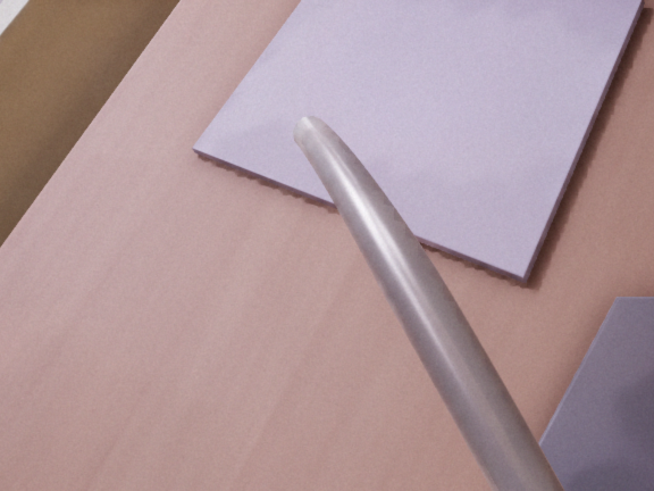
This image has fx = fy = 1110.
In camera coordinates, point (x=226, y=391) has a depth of thirty centimetres.
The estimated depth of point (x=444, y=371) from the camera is sixteen centimetres.
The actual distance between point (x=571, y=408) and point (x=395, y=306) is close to ten centimetres.
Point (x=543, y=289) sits twenty-eight centimetres from the camera.
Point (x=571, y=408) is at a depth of twenty-five centimetres.
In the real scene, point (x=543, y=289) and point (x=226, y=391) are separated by nine centimetres, point to point.
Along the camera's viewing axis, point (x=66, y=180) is thirty-nine centimetres out.
